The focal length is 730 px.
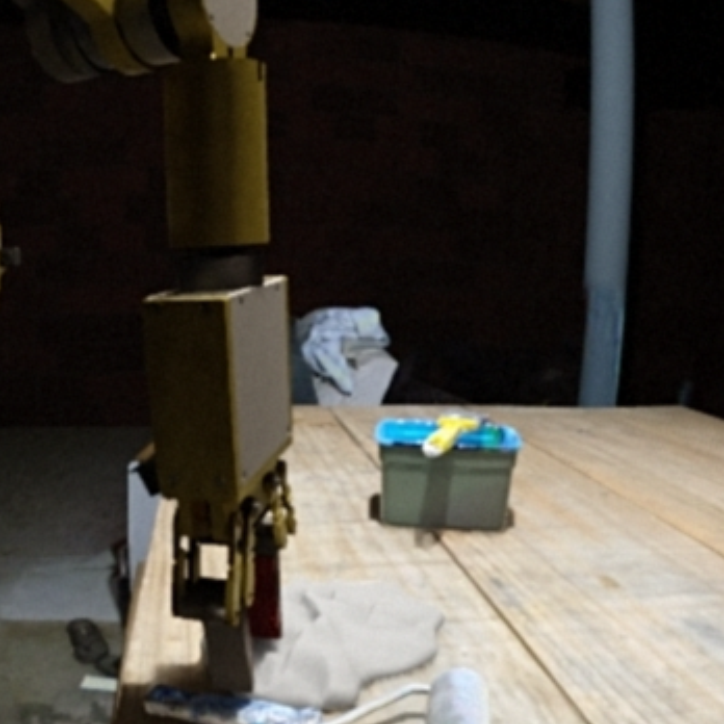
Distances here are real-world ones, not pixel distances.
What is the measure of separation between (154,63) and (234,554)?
0.797 feet

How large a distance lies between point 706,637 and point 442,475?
29.9 centimetres

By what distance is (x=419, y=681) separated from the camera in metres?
0.431

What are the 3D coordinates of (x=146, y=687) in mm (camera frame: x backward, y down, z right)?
(-408, 201, -135)

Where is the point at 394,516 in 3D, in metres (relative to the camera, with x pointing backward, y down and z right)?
(-0.711, 0.153, 0.032)

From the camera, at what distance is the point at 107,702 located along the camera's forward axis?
1500mm

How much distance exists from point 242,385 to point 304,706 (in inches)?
7.83

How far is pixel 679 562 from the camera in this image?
2.082 feet

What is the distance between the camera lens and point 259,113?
322mm

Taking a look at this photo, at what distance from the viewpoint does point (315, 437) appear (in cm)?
112.1

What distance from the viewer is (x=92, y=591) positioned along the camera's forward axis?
2.095 metres

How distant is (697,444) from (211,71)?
1.134 m

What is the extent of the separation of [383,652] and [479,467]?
282 millimetres

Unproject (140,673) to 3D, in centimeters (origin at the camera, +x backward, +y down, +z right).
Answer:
(-42.5, 19.9, -14.4)

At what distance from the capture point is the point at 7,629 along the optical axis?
179.3 centimetres

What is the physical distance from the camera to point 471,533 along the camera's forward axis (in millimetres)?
708

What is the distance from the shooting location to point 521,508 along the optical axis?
31.30 inches
